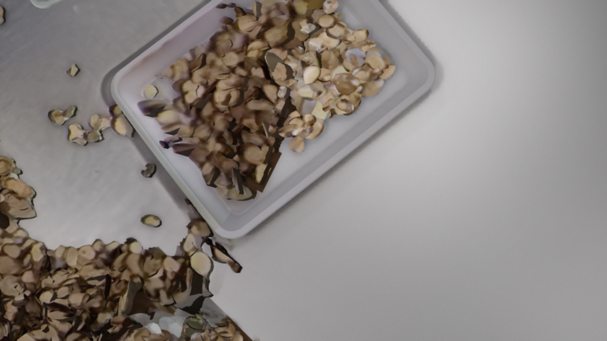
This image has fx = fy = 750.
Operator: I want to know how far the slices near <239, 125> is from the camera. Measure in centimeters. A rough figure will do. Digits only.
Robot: 75
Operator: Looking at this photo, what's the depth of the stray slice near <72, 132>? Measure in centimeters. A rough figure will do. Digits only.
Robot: 77
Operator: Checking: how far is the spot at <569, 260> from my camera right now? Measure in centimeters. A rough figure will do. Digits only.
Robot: 72
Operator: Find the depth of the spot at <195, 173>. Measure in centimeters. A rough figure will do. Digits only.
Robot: 75
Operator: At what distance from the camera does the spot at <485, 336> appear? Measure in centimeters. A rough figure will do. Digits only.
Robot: 71
